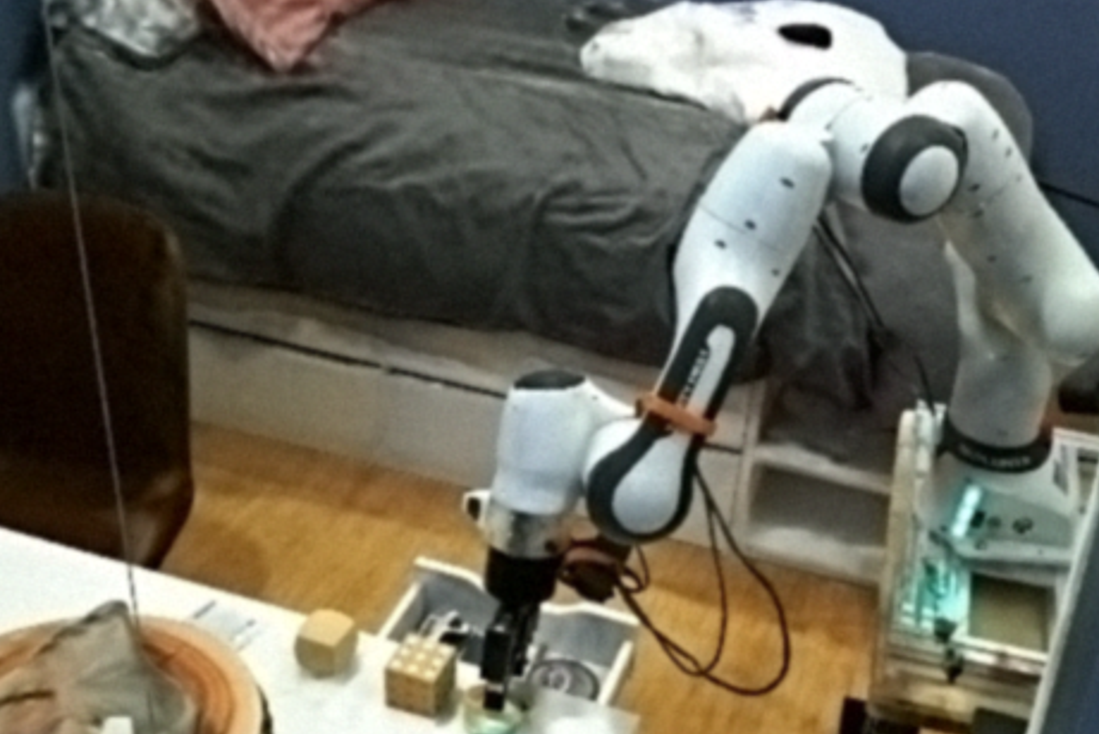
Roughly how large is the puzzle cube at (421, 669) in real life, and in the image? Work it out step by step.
Actual size ≈ 7.6 cm
Edge pixels: (409, 712), (430, 640)
Apparent size = √((430 - 409)² + (712 - 640)²) = 75 px
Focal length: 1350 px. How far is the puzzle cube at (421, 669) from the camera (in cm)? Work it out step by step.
Distance from the camera = focal length · actual size / apparent size = 1350 · 7.6 / 75 = 136.8 cm
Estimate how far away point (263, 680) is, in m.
1.437
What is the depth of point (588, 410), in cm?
133.0
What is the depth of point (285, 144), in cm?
265.3
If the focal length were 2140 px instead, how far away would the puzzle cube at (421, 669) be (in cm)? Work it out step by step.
Distance from the camera = focal length · actual size / apparent size = 2140 · 7.6 / 75 = 216.9 cm
